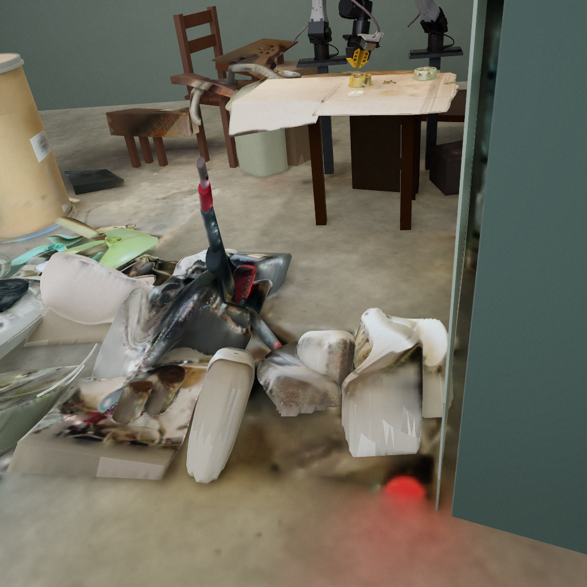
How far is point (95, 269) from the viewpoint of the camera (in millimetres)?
1406

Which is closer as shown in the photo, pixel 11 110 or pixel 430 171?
pixel 11 110

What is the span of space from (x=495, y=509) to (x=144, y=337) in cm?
96.2

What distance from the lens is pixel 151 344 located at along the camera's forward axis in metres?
1.441

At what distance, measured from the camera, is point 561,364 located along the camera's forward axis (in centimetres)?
73.6

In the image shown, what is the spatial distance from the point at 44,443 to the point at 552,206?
107.4 cm

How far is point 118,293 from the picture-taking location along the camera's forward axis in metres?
1.434

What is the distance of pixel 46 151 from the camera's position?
7.277 ft

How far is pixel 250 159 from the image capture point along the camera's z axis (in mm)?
2572

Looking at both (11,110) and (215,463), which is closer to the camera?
(215,463)

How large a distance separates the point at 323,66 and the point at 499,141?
180.5 cm

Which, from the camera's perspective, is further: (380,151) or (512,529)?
(380,151)

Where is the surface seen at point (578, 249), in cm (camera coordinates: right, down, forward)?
(34.2, -5.3, 64.3)

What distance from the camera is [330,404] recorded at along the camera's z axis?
1.201 m

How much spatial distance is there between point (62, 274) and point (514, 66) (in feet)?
3.915

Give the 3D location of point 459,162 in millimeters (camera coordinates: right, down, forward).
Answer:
(660, -521, 2128)

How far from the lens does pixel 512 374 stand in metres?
0.776
